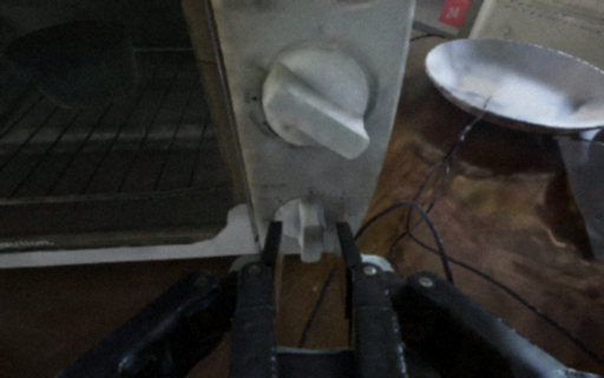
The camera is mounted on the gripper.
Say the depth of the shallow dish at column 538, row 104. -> It's 34.4 cm away.
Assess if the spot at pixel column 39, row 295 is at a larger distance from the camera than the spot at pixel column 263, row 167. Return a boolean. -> True
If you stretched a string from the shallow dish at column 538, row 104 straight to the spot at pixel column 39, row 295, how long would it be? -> Straight line: 52.7 cm.
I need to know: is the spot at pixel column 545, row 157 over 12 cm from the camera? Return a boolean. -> True
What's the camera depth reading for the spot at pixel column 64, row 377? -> It's about 6.7 cm away.
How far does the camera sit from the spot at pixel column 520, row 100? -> I'd estimate 34.9 cm.
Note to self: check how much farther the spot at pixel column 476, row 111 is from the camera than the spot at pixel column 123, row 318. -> The spot at pixel column 476, row 111 is farther by 11.5 cm.
